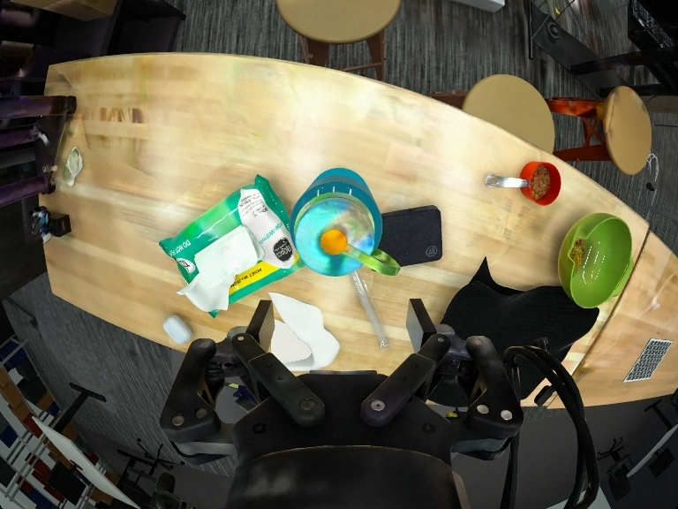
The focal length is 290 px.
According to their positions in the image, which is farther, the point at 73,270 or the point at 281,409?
the point at 73,270

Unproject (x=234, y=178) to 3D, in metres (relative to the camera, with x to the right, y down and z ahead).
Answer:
(-0.166, -0.120, 0.430)

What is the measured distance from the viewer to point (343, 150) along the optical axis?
1.356 feet

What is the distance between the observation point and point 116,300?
52.4cm

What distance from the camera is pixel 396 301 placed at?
0.506 meters

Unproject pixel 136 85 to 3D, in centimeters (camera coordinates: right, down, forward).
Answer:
(-35.7, -29.8, 36.3)

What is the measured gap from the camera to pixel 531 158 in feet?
1.325

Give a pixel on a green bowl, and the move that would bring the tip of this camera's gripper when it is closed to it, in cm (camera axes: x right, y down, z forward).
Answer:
(610, 257), offset (57.0, -2.6, 22.8)

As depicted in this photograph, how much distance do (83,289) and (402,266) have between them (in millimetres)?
739

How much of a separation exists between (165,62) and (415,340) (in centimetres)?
53.7

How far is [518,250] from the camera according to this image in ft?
1.528

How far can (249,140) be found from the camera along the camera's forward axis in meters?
0.408

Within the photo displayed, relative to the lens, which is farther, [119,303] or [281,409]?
[119,303]

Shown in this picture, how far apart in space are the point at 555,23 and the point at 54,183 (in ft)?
6.882

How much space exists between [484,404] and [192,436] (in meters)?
0.112

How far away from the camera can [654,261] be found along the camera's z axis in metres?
0.466

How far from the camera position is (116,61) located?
34.0cm

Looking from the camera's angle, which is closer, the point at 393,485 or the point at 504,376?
the point at 393,485
